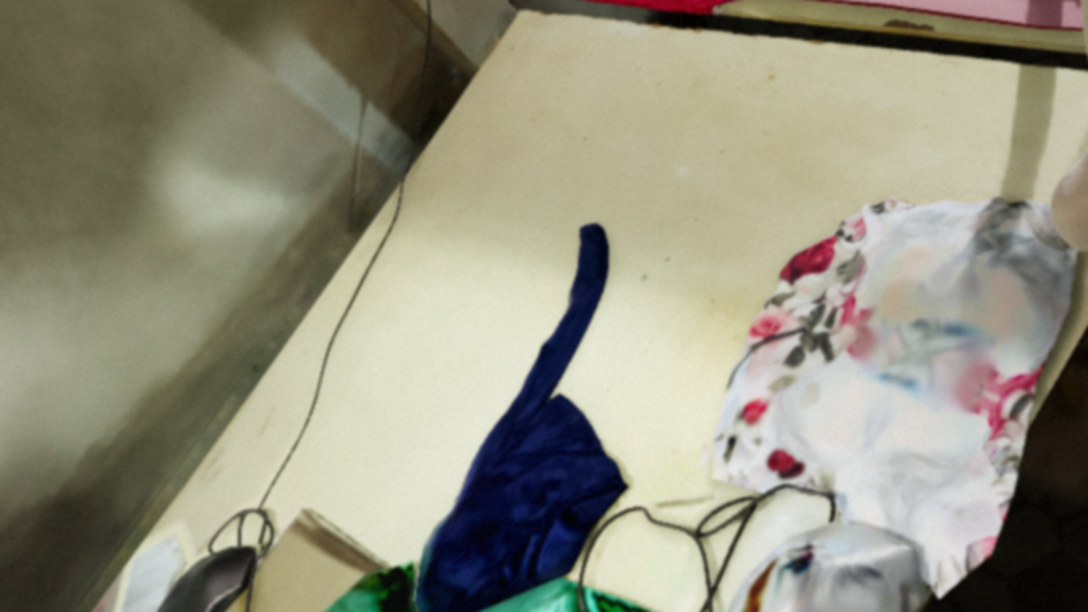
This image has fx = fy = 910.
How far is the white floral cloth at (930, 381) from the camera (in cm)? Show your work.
Physical size ≈ 49.4 cm
Edges: (750, 327), (1031, 412)
Size in the image = √((1031 − 750)² + (412 − 327)²) = 294 px
Distance from the camera = focal length × physical size ÷ size in the image = 910 × 49.4 ÷ 294 = 152.9 cm
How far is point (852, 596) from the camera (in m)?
1.28
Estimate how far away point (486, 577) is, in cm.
174.9
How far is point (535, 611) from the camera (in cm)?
165.8
